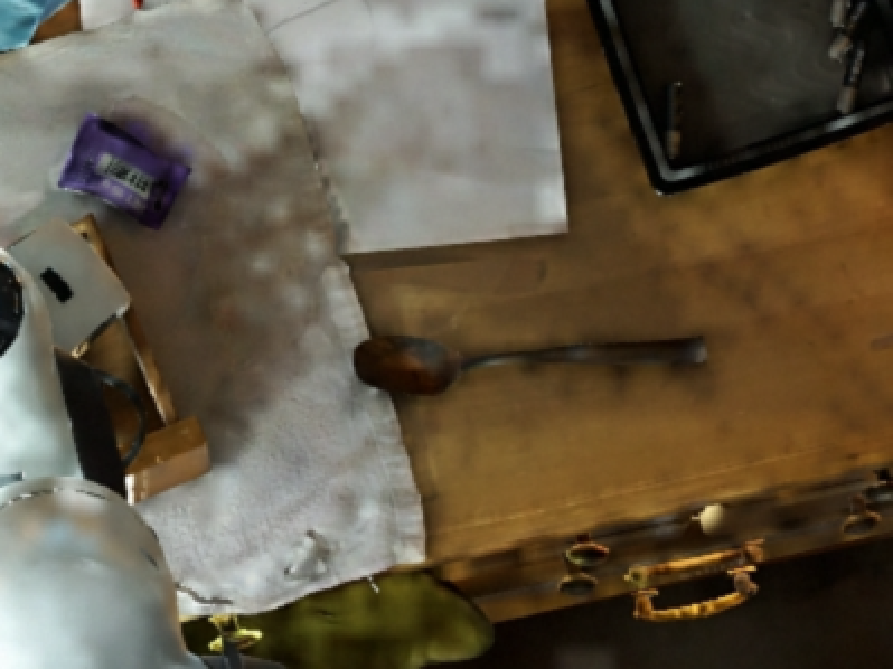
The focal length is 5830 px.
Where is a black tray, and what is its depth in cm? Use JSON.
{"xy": [746, 63], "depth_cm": 342.6}
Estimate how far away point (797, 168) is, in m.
3.431
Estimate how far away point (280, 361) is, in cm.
342.0
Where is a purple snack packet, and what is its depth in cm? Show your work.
Position in the image: (124, 171)
Edge pixels: (72, 148), (174, 199)
Size in pixels = sqrt((174 - 72)^2 + (199 - 148)^2) = 114 px
Actual size ≈ 6.8 cm
Distance from the camera = focal length * actual size / size in pixels = 5830 * 6.8 / 114 = 347.8 cm
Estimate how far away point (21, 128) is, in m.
3.456
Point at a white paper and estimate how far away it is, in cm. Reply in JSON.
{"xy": [388, 48], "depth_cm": 345.5}
